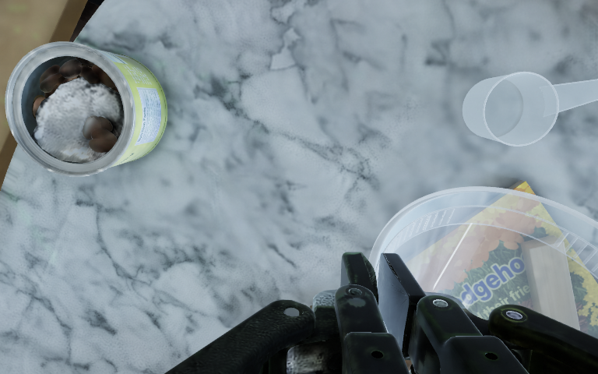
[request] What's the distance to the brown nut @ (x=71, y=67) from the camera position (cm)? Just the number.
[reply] 29.4
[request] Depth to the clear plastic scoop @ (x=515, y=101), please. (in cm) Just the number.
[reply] 32.1
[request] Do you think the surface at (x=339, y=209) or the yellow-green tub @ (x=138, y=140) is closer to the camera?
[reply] yellow-green tub @ (x=138, y=140)
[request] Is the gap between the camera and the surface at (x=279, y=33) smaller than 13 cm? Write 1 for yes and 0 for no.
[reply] 0
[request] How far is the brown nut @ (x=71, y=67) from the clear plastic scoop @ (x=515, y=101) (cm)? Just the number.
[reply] 31.3
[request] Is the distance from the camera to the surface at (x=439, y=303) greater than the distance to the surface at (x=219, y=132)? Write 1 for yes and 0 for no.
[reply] 0
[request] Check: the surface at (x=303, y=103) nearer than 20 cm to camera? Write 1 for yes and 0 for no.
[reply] 0
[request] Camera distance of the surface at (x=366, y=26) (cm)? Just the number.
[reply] 31.9
